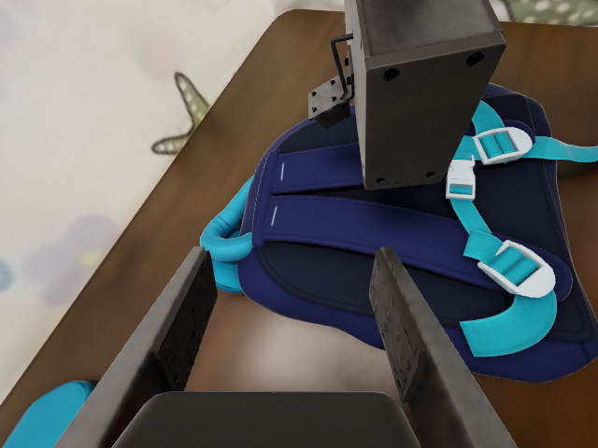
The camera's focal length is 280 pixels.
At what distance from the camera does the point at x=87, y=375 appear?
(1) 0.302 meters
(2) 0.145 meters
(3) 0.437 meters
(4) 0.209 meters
(1)
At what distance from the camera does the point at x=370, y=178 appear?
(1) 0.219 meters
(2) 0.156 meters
(2)
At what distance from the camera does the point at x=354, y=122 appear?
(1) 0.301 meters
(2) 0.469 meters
(1)
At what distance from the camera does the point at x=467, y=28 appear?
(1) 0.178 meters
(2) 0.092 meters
(2)
